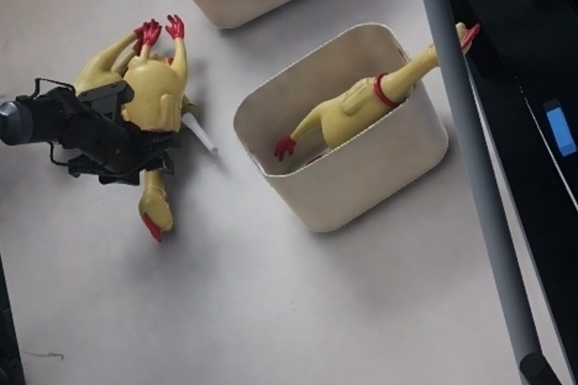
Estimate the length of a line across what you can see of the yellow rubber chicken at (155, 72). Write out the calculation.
Physical size: about 8.8 cm
Edges: (126, 71), (188, 74)
Size in pixels = sqrt((188 - 126)^2 + (74 - 71)^2) = 62 px
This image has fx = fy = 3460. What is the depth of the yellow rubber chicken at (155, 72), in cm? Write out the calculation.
Distance = focal length * physical size / size in pixels = 3460 * 8.8 / 62 = 491.1 cm
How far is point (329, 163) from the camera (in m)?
4.467
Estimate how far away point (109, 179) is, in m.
4.663
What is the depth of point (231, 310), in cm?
456.3
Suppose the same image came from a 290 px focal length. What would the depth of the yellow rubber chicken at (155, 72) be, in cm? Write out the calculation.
Distance = focal length * physical size / size in pixels = 290 * 8.8 / 62 = 41.2 cm
